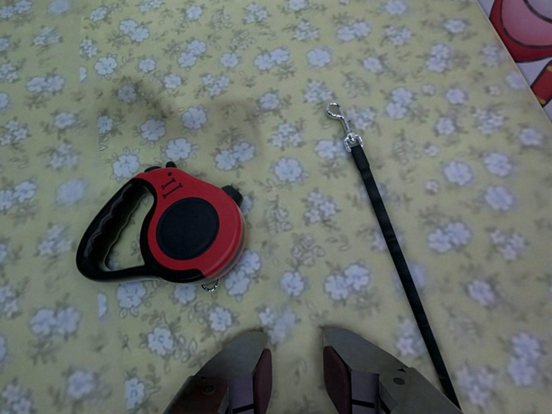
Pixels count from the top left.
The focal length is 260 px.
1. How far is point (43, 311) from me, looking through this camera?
Maybe 8.1 inches.
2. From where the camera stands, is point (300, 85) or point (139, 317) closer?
Point (139, 317).
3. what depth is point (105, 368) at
Depth: 7.6 inches.
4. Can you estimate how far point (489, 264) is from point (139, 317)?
It's about 11.0 inches.
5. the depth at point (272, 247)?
8.5 inches from the camera.
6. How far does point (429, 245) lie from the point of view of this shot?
The depth is 8.5 inches.
